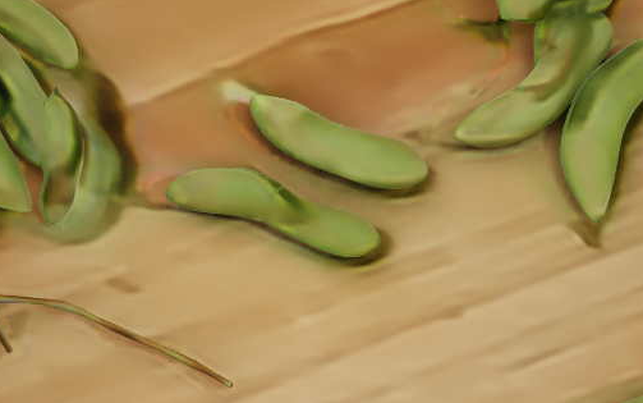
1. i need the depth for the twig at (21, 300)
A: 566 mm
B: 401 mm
A
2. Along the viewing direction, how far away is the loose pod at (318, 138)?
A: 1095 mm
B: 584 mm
B
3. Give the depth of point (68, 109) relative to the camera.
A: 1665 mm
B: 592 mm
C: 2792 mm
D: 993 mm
B
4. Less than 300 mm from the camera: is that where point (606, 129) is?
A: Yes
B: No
B
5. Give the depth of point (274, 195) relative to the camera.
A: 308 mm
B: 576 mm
B
